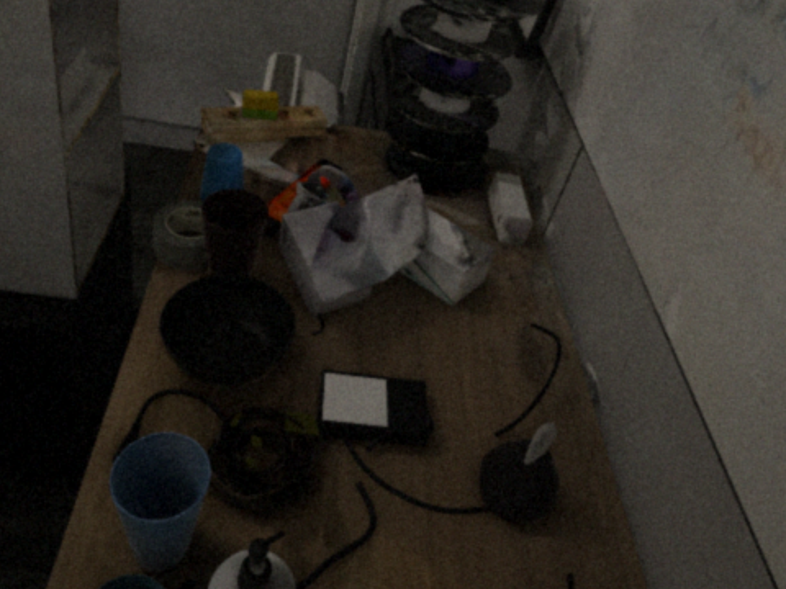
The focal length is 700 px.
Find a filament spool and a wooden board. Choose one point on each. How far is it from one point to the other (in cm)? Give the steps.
Filament spool: pixel (433, 172), depth ~ 132.7 cm
Wooden board: pixel (287, 125), depth ~ 130.2 cm
Difference across the image ~ 28.8 cm
Depth difference = 132.7 - 130.2 = 2.5 cm
Distance = sqrt(difference across the image**2 + depth difference**2) = sqrt(28.8**2 + 2.5**2) = 28.9 cm
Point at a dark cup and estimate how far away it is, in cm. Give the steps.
Position in the image: (230, 249)
Edge pixels: (205, 232), (263, 232)
Size in the image = 263 - 205 = 58 px
Real size ~ 7.7 cm
Depth = focal length * real size / size in the image = 700 * 7.7 / 58 = 92.9 cm
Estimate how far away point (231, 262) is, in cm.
95.9
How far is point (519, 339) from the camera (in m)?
1.042
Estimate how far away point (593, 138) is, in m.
1.107
